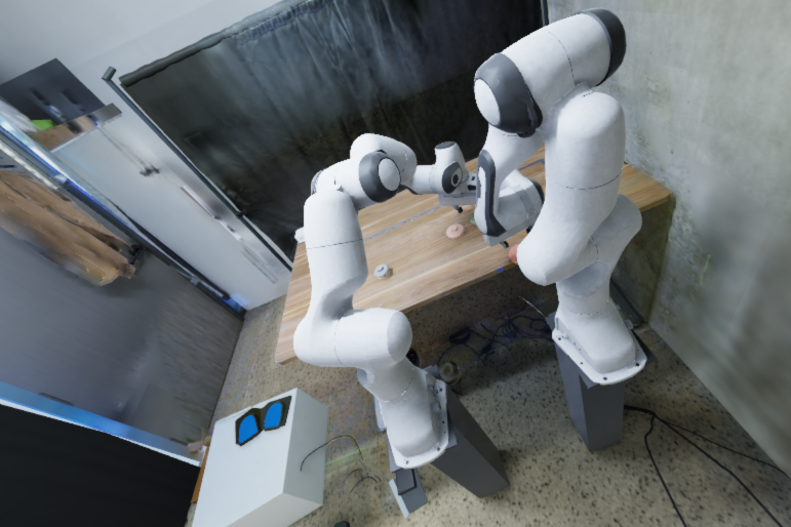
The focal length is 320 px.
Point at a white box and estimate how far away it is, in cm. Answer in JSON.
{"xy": [250, 505], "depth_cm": 134.5}
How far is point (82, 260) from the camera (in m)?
1.61
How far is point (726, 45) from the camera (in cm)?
73.0
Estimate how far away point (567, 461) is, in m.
1.34
